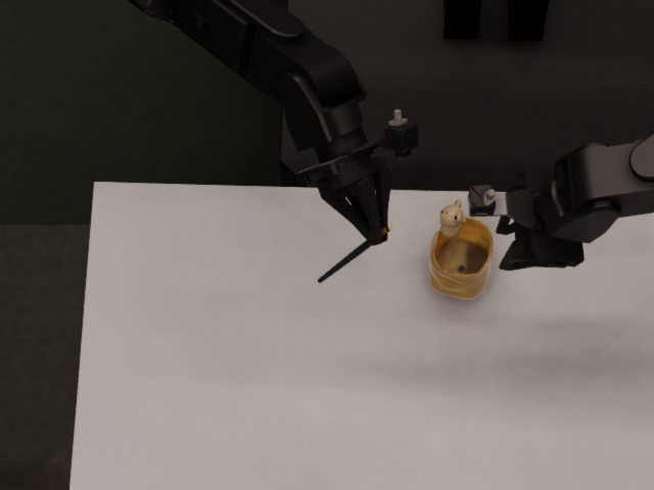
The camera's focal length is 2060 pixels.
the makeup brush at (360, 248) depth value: 2.19 metres
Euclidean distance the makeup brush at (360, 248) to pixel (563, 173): 0.23 metres
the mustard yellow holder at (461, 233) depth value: 2.40 metres
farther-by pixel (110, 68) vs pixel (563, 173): 1.14 metres
